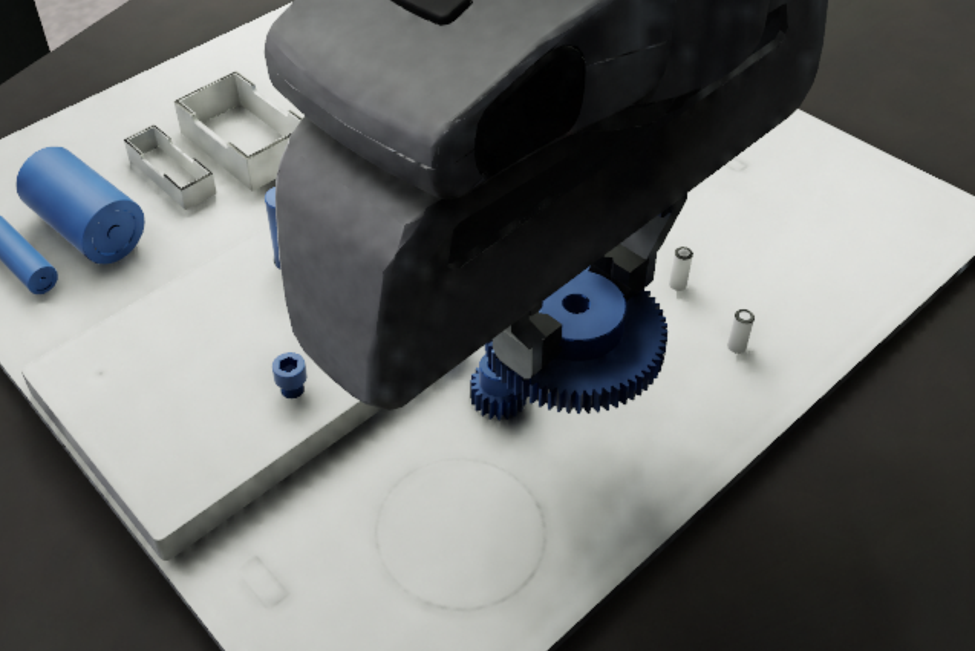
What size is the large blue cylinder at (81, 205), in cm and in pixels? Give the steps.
True size ≈ 6.6 cm
Edge pixels: (27, 158), (132, 248)
Size in pixels = √((132 − 27)² + (248 − 158)²) = 138 px
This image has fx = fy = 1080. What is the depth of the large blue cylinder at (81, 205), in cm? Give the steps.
Depth = focal length × true size / size in pixels = 1080 × 6.6 / 138 = 51.7 cm
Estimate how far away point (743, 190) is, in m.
0.511
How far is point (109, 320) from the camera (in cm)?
45.2
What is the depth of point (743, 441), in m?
0.408
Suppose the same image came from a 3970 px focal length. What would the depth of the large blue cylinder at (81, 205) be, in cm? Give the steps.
Depth = focal length × true size / size in pixels = 3970 × 6.6 / 138 = 189.9 cm
